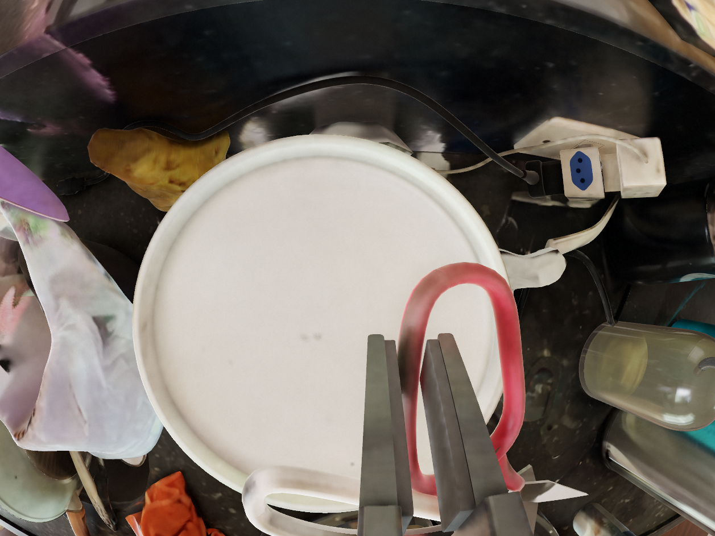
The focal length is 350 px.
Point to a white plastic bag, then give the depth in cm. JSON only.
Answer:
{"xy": [528, 268], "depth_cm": 23.0}

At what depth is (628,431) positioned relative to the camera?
0.979 feet

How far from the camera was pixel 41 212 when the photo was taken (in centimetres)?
10.1

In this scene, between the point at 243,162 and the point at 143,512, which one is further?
the point at 143,512

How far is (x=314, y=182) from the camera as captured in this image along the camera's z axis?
0.162m

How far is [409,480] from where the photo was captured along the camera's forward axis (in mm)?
59

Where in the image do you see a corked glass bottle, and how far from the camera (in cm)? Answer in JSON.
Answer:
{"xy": [635, 362], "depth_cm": 25.2}

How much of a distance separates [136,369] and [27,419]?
101 millimetres

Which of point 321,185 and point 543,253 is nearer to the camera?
point 321,185

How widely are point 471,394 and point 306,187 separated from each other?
4.72 inches

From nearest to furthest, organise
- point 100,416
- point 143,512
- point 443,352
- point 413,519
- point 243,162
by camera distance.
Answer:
point 443,352 < point 243,162 < point 100,416 < point 413,519 < point 143,512

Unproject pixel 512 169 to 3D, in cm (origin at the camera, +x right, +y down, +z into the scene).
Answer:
(12.2, -7.7, 25.3)

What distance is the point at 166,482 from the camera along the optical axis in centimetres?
30.2

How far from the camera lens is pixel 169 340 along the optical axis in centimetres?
15.7

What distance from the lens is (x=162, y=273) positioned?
0.158 m

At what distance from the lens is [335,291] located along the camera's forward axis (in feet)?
0.528

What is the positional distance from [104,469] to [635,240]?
66.9cm

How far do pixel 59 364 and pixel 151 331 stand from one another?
91 millimetres

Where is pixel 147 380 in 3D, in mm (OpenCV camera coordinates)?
(-103, 55, 147)
